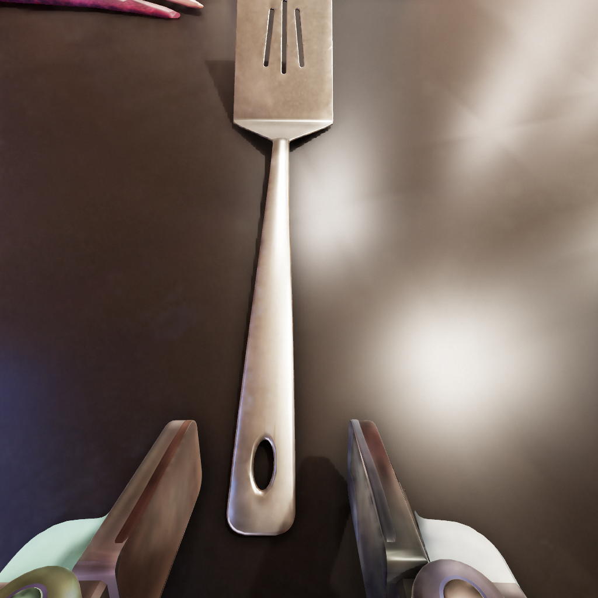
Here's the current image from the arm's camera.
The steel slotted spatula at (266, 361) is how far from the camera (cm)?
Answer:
10.5 cm.
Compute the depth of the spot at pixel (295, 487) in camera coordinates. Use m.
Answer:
0.092 m.
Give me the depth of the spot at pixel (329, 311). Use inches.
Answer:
4.8 in.
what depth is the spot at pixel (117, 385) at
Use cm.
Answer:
10.6 cm.
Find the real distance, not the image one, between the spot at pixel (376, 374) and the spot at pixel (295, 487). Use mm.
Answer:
43 mm.
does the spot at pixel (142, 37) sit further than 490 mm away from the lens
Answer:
No.
